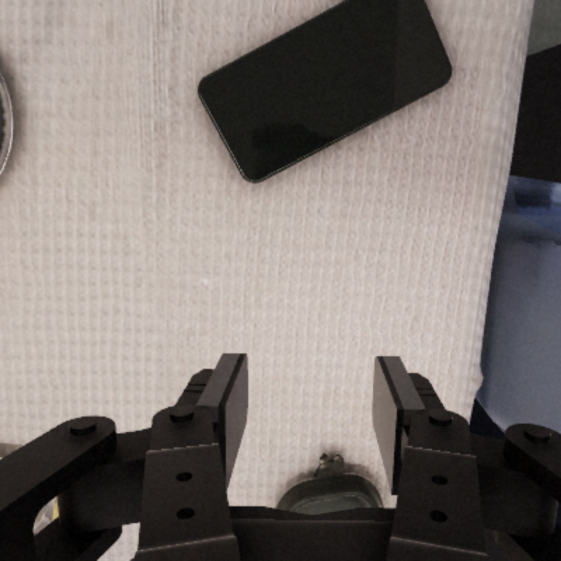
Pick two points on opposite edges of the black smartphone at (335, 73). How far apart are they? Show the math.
Actual size ≈ 15.7 cm
Edges: (218, 135), (434, 22)
Apparent size = √((434 − 218)² + (135 − 22)²) = 244 px
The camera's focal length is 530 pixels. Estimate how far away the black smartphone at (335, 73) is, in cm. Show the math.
Depth = focal length × actual size ÷ apparent size = 530 × 15.7 ÷ 244 = 34.1 cm
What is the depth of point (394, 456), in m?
0.123
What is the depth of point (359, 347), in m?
0.406
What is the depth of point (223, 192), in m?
0.372
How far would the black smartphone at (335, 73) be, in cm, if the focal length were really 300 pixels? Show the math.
Depth = focal length × actual size ÷ apparent size = 300 × 15.7 ÷ 244 = 19.3 cm
